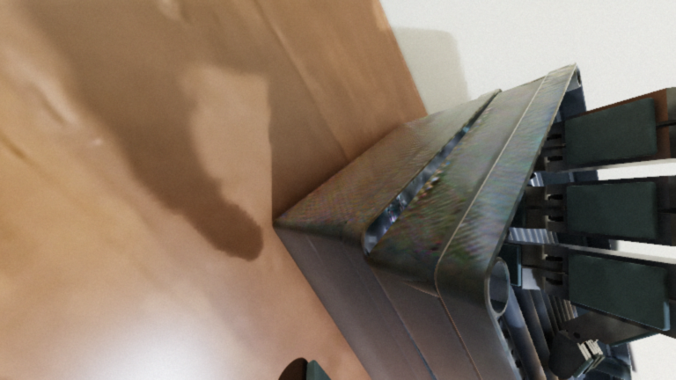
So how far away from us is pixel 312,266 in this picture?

16.8 cm

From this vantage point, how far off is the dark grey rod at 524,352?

18.0 cm

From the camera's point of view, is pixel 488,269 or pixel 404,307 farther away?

pixel 404,307

